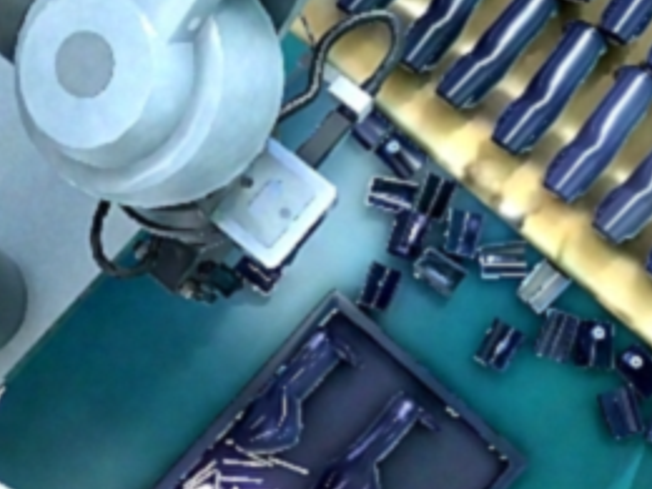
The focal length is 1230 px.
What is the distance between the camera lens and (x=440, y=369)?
0.76m

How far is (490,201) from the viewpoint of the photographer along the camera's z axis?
0.77 m

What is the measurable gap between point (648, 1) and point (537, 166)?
114 mm

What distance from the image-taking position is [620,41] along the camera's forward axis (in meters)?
0.75

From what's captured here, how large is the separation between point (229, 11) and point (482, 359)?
0.39 meters

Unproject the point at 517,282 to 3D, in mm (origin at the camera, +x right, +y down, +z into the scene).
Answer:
(116, 23, 769)

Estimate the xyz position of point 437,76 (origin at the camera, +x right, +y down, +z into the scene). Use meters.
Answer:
(0.068, -0.104, 0.779)

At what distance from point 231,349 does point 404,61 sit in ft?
0.66

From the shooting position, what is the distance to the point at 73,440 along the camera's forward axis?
74.3 cm

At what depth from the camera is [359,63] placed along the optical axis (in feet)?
2.55

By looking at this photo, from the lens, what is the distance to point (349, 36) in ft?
2.56

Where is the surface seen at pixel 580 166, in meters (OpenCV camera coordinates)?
(0.145, -0.045, 0.734)

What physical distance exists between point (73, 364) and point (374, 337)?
0.19 meters

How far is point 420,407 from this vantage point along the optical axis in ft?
2.38

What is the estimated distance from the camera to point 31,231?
4.242 ft

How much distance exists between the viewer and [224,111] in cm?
41.1
